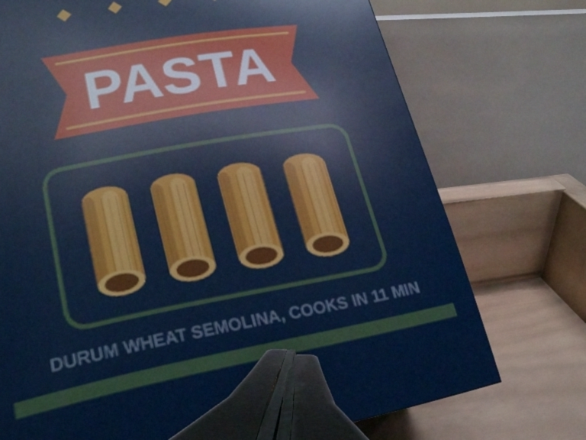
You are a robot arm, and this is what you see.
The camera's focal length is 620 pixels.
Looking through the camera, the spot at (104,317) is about 17.0 cm away.
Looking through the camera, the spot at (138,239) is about 17.8 cm away.
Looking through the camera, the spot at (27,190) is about 17.9 cm away.
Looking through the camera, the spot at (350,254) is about 18.8 cm away.
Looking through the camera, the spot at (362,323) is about 18.2 cm away.
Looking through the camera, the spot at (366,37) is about 21.5 cm away.
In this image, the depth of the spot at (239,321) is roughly 17.6 cm.
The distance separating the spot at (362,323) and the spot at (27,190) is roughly 10.5 cm.
